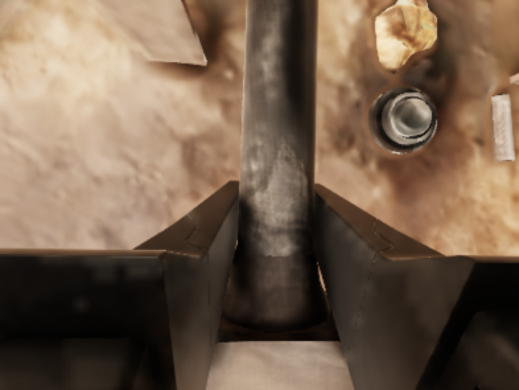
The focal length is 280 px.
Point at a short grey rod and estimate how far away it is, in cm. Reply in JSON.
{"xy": [505, 120], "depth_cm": 18.2}
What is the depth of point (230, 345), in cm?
7.9
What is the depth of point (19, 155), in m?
0.18
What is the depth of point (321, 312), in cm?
8.9
